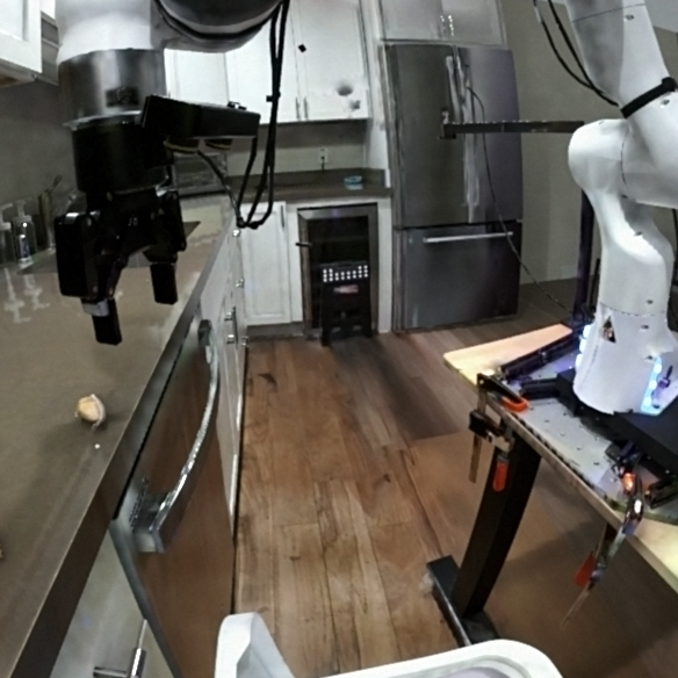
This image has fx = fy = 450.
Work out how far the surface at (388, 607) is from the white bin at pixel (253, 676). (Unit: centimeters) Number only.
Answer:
91.5
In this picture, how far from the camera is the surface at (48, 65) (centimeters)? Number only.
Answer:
83.2
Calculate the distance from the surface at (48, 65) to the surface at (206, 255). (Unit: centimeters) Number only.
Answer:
70.2
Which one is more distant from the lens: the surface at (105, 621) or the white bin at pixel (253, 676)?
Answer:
white bin at pixel (253, 676)
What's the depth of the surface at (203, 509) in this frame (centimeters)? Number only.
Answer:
74.7
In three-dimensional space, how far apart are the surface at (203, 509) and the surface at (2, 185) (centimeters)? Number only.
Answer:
105.0
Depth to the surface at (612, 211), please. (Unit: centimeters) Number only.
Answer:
51.3
